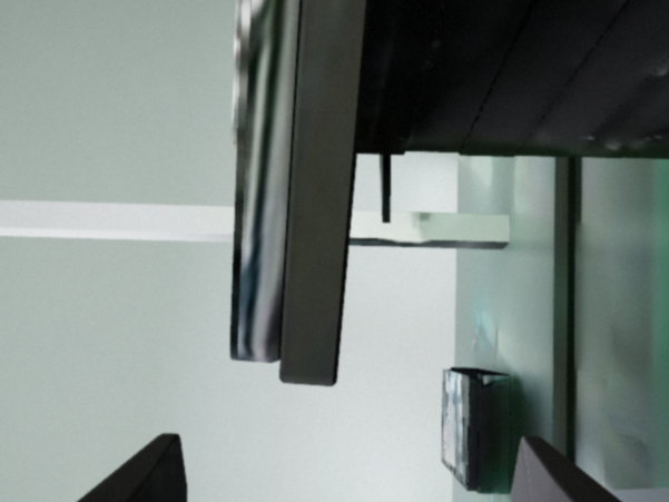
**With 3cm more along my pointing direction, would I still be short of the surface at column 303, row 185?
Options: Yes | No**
Yes

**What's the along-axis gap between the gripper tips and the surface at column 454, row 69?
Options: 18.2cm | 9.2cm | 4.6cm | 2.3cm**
18.2cm

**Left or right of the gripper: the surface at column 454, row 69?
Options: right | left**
right

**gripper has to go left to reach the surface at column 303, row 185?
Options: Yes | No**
Yes

